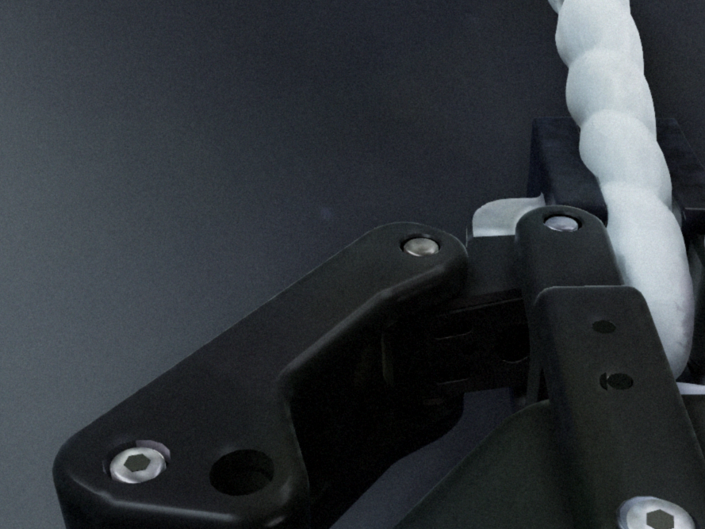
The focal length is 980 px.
The camera sees the spot at pixel (155, 313) at a depth of 18.1 centimeters.
The camera sees the spot at pixel (294, 315) at a depth of 10.9 centimeters.
The camera sees the spot at pixel (491, 313) at a depth of 12.2 centimeters.
The camera sees the spot at pixel (435, 81) at a depth of 20.6 centimeters.
The camera sees the spot at pixel (303, 369) at a depth of 10.2 centimeters.
The camera sees the spot at pixel (617, 323) at a depth of 9.8 centimeters.
The spot at pixel (69, 412) appears at a camera distance of 17.1 centimeters.
